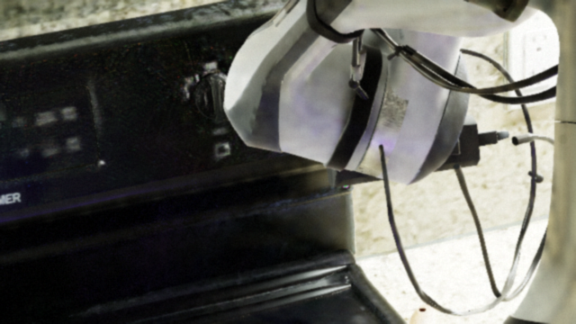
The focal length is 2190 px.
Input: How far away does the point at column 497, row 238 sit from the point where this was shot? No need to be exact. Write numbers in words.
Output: Two hundred forty centimetres
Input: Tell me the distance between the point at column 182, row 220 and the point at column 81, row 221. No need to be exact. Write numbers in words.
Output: Eleven centimetres
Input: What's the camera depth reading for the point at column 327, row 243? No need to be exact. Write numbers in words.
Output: Two hundred twenty-three centimetres
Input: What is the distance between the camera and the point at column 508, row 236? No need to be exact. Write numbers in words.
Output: Two hundred forty centimetres
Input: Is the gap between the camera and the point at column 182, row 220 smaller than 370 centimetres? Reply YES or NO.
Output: YES
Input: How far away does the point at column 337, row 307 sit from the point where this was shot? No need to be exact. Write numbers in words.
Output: Two hundred sixteen centimetres
